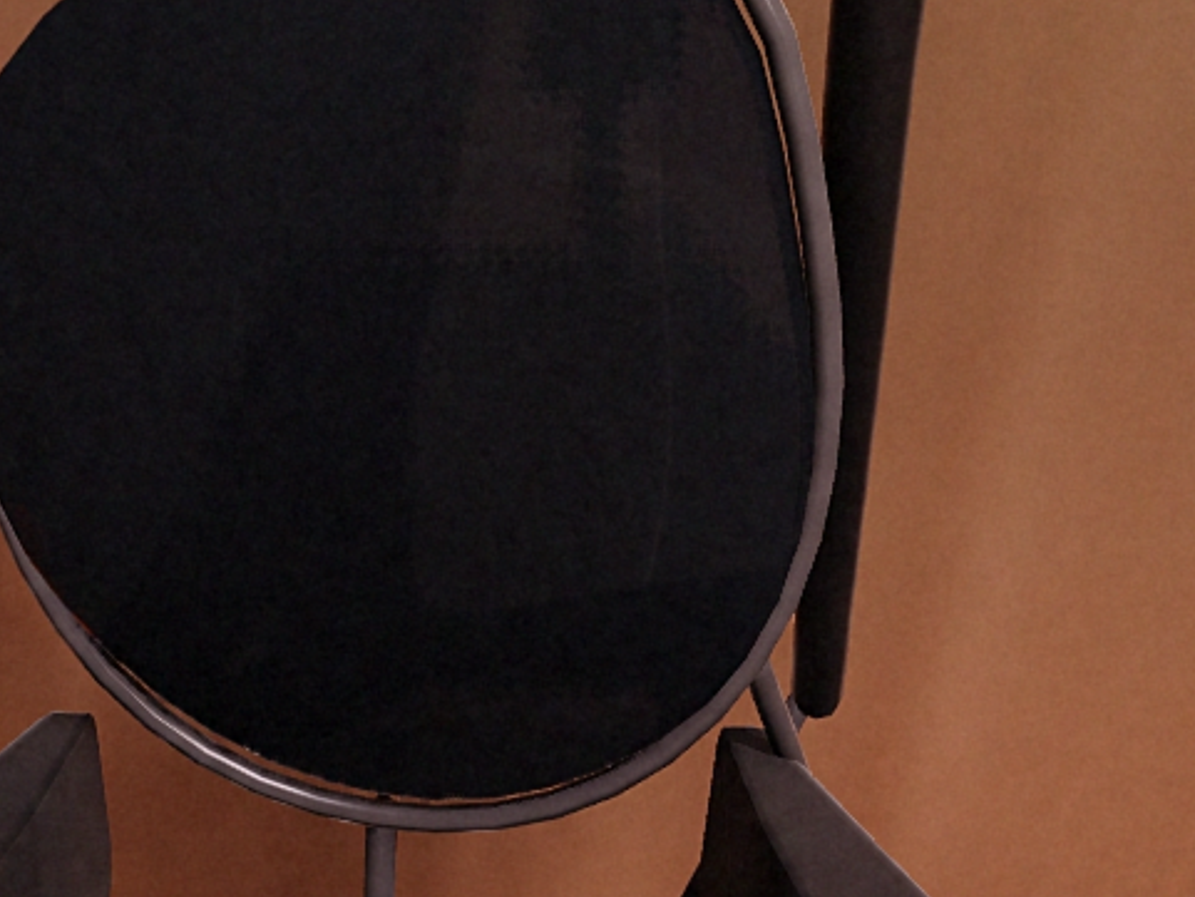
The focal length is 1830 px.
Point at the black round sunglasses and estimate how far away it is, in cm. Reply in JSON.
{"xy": [411, 192], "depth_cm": 8.7}
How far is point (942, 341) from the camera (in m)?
0.160
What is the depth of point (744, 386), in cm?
8.9
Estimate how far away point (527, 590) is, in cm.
9.6
